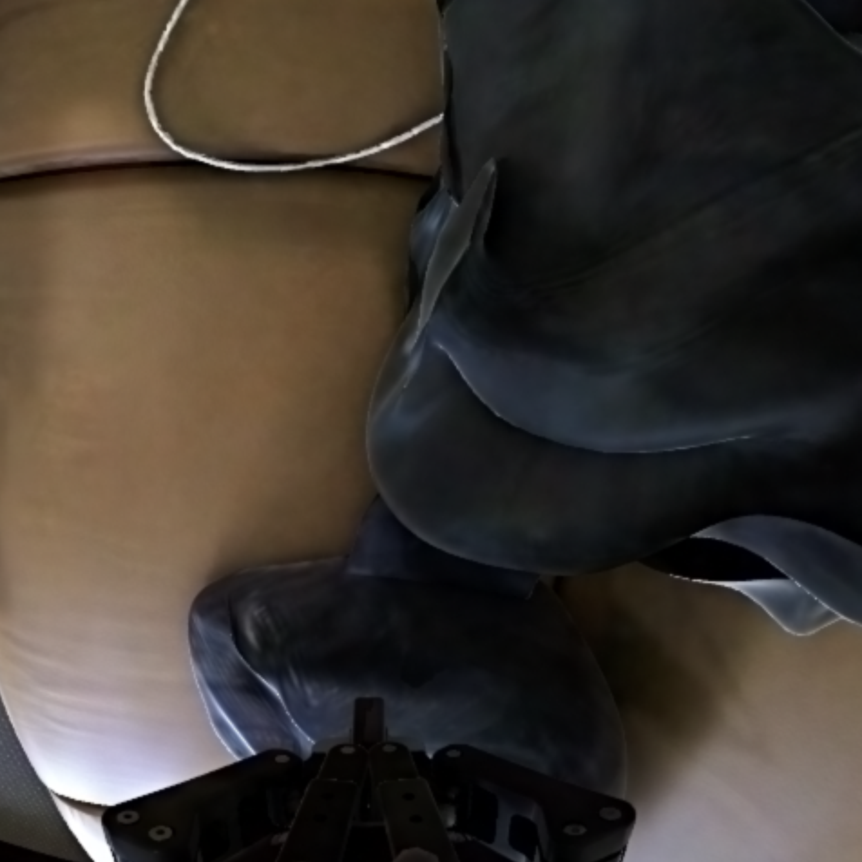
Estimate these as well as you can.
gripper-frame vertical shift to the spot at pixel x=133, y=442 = Up: 111 mm.
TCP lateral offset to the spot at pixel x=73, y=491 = Left: 185 mm.
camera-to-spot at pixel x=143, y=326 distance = 269 mm.
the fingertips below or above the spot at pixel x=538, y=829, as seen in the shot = Above.
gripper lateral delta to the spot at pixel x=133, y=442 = Left: 139 mm.
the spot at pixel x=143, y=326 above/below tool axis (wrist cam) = Up: 175 mm.
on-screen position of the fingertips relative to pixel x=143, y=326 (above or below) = Below.
